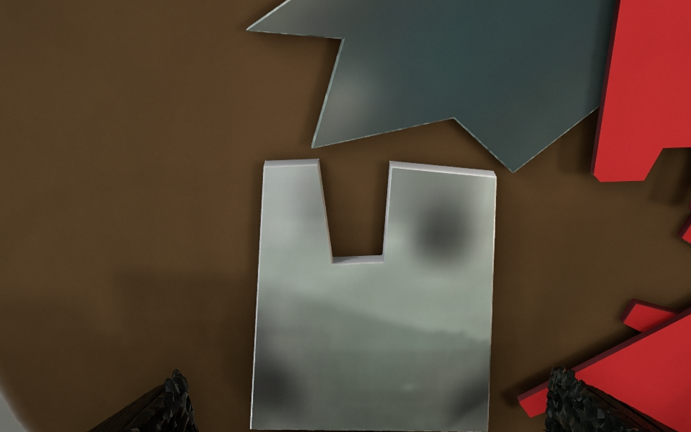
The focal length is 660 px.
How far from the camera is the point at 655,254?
141mm

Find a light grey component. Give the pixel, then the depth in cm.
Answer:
[404, 362], 14.8 cm

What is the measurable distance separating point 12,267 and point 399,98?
89 mm

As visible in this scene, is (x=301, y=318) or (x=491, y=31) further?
(x=301, y=318)

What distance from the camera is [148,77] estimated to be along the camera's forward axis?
125 mm

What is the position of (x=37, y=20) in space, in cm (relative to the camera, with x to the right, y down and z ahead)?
(-5.6, -3.6, 12.0)

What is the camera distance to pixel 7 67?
0.406 ft

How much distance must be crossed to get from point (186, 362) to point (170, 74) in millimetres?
66

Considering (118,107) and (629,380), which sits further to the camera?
(629,380)

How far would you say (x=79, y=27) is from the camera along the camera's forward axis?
0.121 metres

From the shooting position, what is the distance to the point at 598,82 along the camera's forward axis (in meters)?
0.122

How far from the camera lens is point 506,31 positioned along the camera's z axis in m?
0.118

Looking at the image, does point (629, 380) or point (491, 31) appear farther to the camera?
point (629, 380)

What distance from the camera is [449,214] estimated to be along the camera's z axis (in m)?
0.133

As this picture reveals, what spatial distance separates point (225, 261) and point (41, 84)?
0.163 ft

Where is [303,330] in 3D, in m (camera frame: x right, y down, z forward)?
(-0.009, 0.025, 0.145)

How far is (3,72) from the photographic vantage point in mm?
124

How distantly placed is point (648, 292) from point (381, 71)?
0.077 metres
